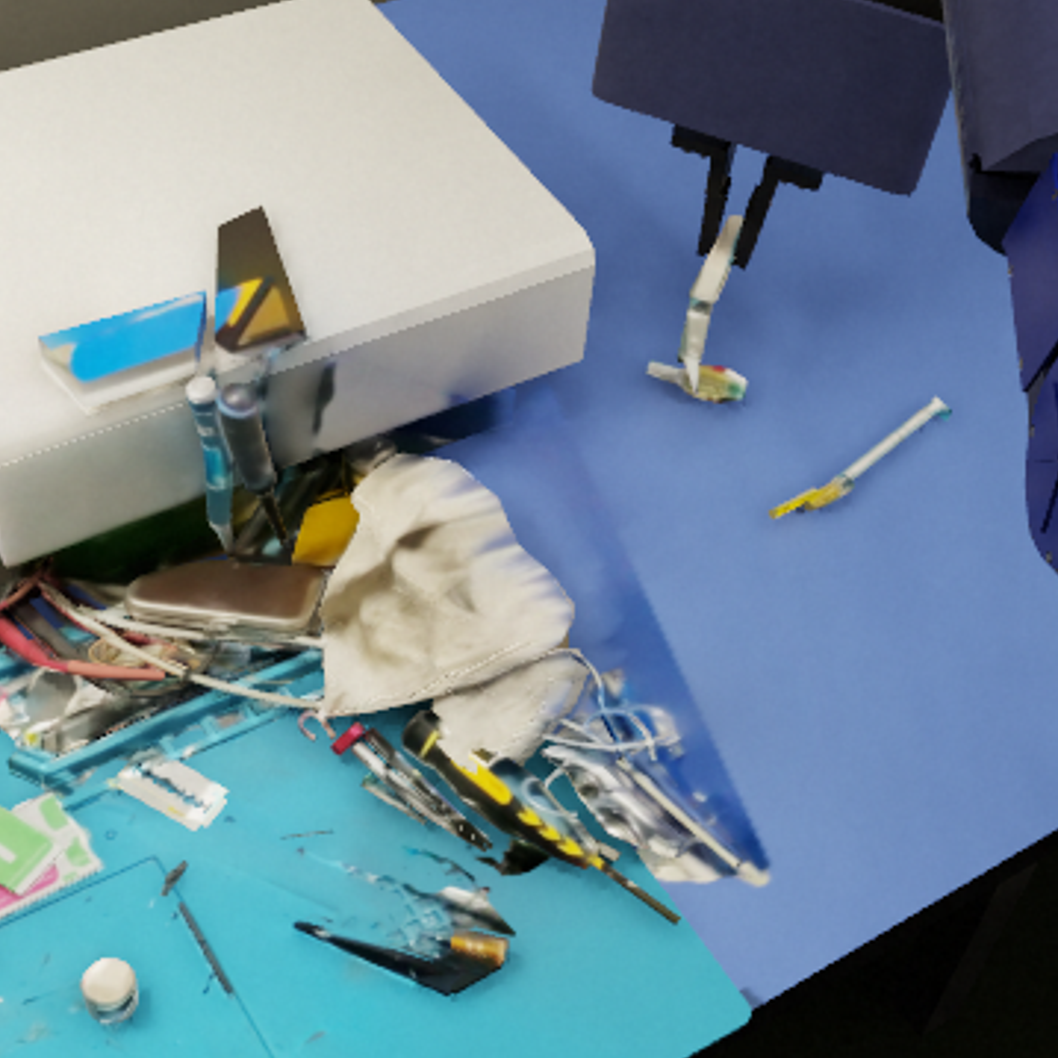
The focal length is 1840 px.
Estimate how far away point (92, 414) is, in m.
0.696
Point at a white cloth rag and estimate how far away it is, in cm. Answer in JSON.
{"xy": [484, 626], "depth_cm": 73.2}
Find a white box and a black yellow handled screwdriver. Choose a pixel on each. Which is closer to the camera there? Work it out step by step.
White box: at (446, 240), depth ≈ 77.6 cm
Black yellow handled screwdriver: at (499, 797), depth ≈ 70.2 cm
Depths: 70.2 < 77.6
Closer to the camera: black yellow handled screwdriver
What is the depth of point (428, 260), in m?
0.766
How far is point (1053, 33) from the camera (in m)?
0.528
